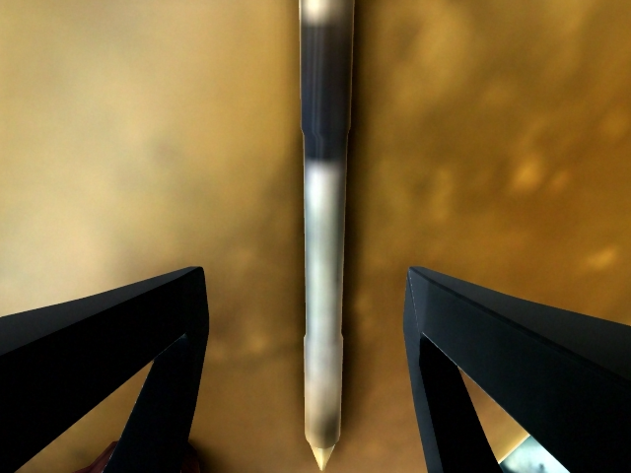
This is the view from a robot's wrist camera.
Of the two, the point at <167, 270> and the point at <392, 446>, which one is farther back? the point at <392, 446>
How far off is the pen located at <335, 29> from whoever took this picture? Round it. 3 inches
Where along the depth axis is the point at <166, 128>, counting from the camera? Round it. 4 inches
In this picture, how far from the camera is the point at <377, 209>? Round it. 4 inches
